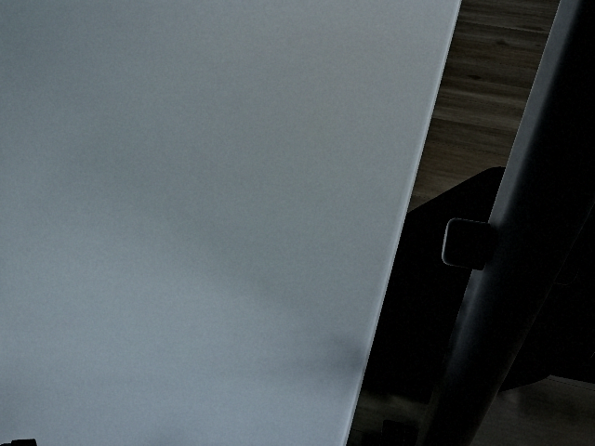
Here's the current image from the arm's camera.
Can you estimate how far the spot at x=519, y=172 is from the spot at x=450, y=404?
Options: 10 cm | 15 cm | 22 cm | 6 cm
=> 15 cm
Which sits further from the lens, the spot at x=441, y=343 or the spot at x=524, y=39?
Options: the spot at x=524, y=39 | the spot at x=441, y=343
=> the spot at x=524, y=39
Give me the direct distance from the spot at x=528, y=353 to the spot at x=524, y=39.
Options: 29 cm | 15 cm | 59 cm | 119 cm
=> 119 cm
Compute the depth of the spot at x=450, y=404 in camera coordinates.
Options: 29 cm | 17 cm
=> 29 cm
From the camera, how far is the spot at x=511, y=421?
Options: 29 cm | 56 cm | 211 cm | 108 cm
=> 108 cm
Could you estimate how far the spot at x=528, y=353 is from the camera?
Options: 149 cm | 102 cm
=> 102 cm
Please report the distance between the lens and the spot at x=519, y=172.
Options: 82 cm | 39 cm | 18 cm
=> 18 cm
